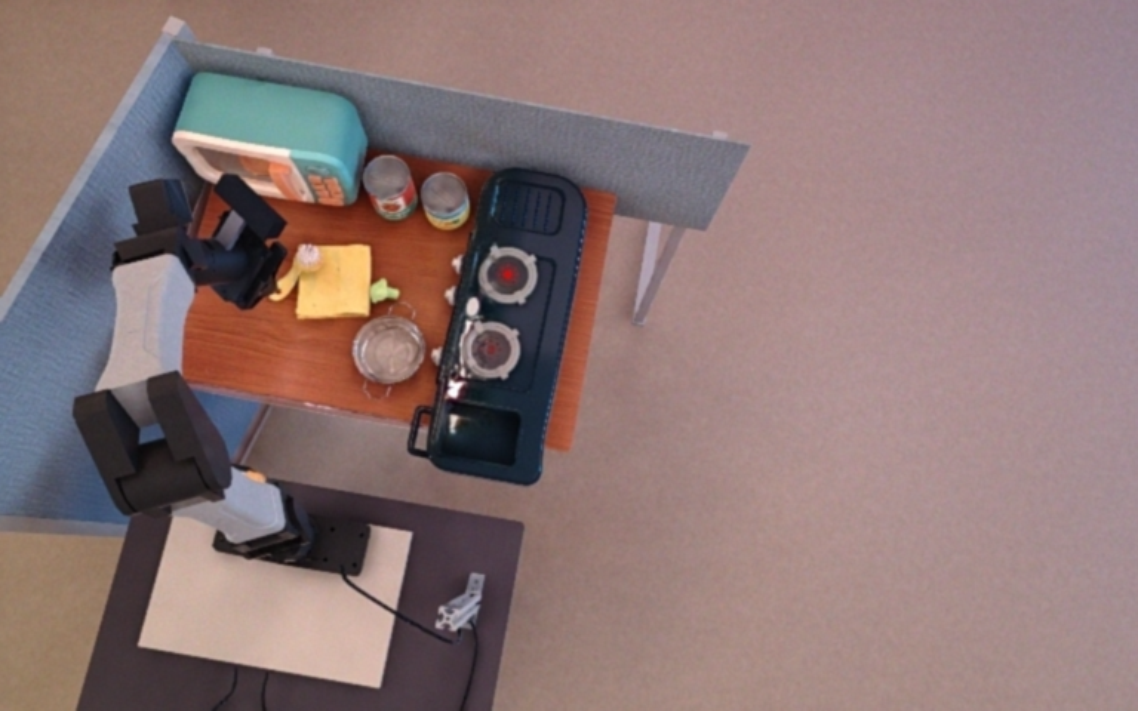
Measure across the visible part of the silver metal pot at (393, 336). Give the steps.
True span ≈ 9.9 cm
Edges: (355, 364), (424, 343)
Span in pixels = sqrt((424 - 355)^2 + (364 - 343)^2) = 72 px
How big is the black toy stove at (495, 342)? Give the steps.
True span ≈ 45.0 cm
Edges: (471, 476), (527, 169)
Span in pixels = sqrt((527 - 471)^2 + (476 - 169)^2) = 312 px
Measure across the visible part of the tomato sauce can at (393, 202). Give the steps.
True span ≈ 6.4 cm
Edges: (374, 208), (417, 195)
Span in pixels = sqrt((417 - 374)^2 + (208 - 195)^2) = 45 px
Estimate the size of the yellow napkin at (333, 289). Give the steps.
True span ≈ 10.6 cm
Edges: (333, 245), (333, 316)
Span in pixels = 316 - 245 = 71 px
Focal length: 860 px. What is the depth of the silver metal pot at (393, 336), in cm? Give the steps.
Distance = focal length * true span / span in pixels = 860 * 9.9 / 72 = 118.2 cm
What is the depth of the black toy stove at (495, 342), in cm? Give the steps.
Distance = focal length * true span / span in pixels = 860 * 45.0 / 312 = 124.0 cm
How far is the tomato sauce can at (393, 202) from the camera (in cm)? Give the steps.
Distance = focal length * true span / span in pixels = 860 * 6.4 / 45 = 122.3 cm
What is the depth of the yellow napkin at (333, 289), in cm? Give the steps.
Distance = focal length * true span / span in pixels = 860 * 10.6 / 71 = 128.4 cm
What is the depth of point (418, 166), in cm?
129.3
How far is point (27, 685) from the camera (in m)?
1.768
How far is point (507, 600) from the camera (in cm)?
116.0
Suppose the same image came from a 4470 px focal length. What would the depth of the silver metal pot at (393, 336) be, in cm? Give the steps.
Distance = focal length * true span / span in pixels = 4470 * 9.9 / 72 = 614.6 cm
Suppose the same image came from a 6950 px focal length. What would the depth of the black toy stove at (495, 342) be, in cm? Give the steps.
Distance = focal length * true span / span in pixels = 6950 * 45.0 / 312 = 1002.4 cm
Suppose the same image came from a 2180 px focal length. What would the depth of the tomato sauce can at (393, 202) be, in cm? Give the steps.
Distance = focal length * true span / span in pixels = 2180 * 6.4 / 45 = 310.0 cm
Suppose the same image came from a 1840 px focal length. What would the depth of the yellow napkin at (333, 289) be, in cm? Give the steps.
Distance = focal length * true span / span in pixels = 1840 * 10.6 / 71 = 274.7 cm
